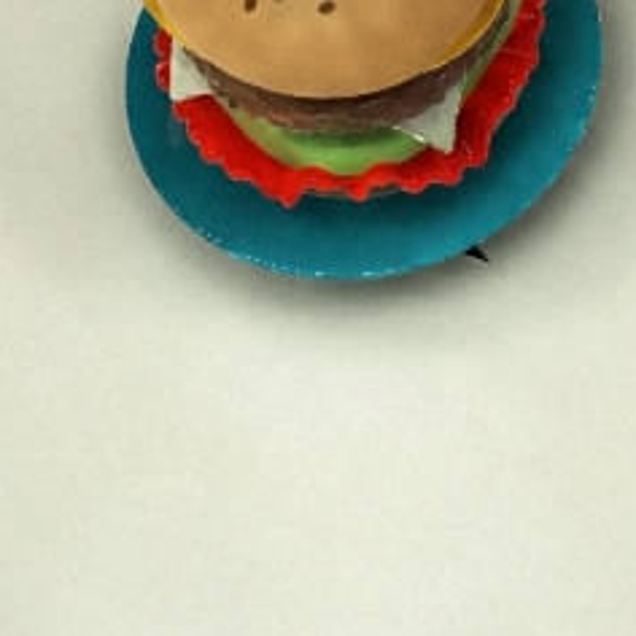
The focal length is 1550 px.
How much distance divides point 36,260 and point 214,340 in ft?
0.143

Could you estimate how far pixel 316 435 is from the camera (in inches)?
11.91

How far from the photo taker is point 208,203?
0.315 meters

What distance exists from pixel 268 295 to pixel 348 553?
0.057 meters

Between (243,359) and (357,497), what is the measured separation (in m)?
0.038

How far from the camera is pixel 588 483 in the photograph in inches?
11.33

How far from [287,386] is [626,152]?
84mm

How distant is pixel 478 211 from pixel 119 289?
0.076 m

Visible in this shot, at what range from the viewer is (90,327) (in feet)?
1.054

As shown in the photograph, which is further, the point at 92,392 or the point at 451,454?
the point at 92,392

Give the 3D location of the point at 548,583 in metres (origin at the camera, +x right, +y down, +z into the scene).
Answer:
(0.042, 0.049, 0.282)

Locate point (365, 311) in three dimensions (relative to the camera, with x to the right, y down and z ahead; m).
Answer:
(0.009, -0.001, 0.311)

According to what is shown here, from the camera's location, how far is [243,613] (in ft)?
0.957

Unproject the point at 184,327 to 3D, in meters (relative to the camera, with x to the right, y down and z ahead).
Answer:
(-0.027, 0.002, 0.317)

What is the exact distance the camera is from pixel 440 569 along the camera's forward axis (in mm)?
287

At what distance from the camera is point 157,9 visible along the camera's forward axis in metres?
0.288

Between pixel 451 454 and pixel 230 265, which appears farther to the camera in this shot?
pixel 230 265

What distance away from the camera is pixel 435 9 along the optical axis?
0.872 ft

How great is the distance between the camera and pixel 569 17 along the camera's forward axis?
315 mm

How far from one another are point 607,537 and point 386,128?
0.087 meters
